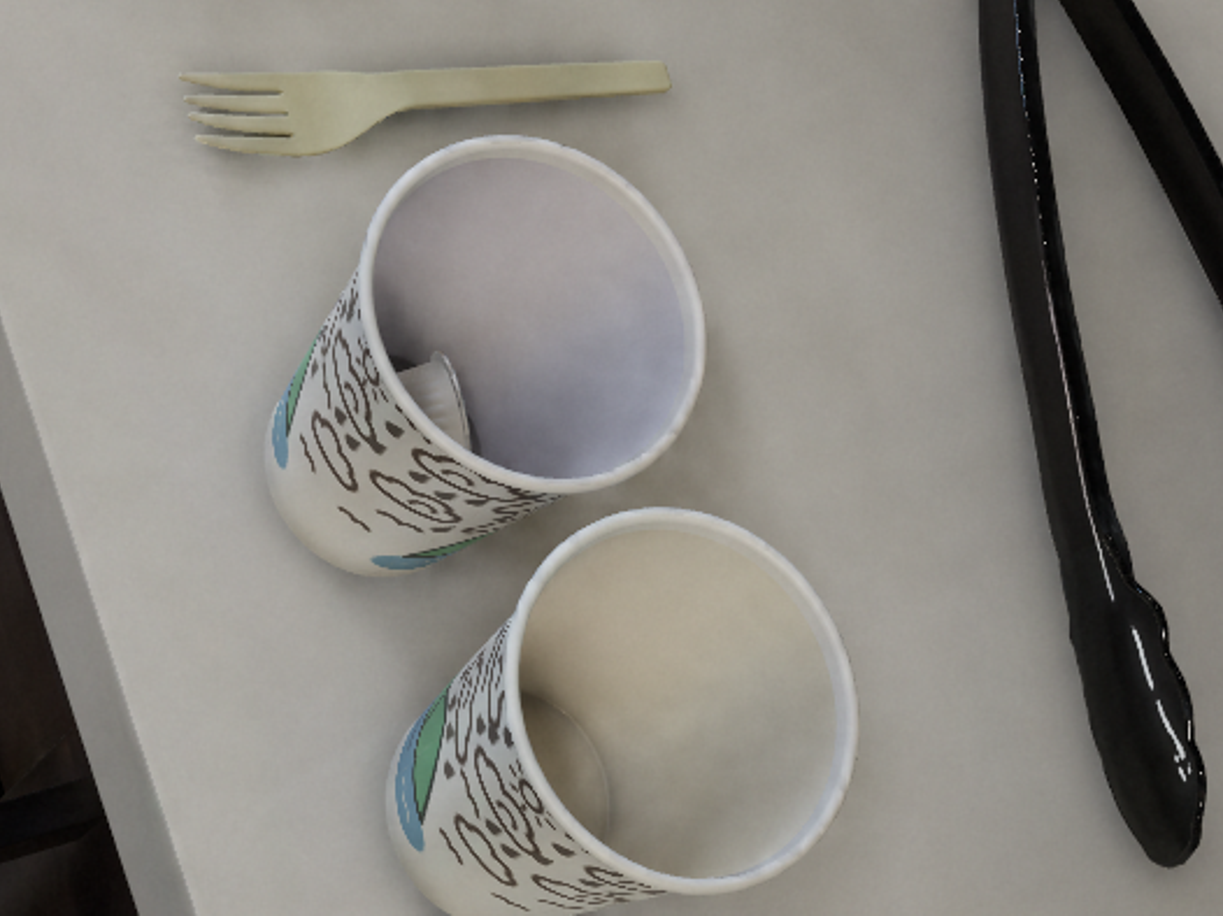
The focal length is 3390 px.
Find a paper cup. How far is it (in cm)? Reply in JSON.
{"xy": [612, 659], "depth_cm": 85.0}
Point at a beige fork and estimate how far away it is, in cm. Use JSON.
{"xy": [312, 112], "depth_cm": 92.0}
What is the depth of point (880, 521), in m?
0.948
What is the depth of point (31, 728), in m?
1.020
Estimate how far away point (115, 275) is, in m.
0.878
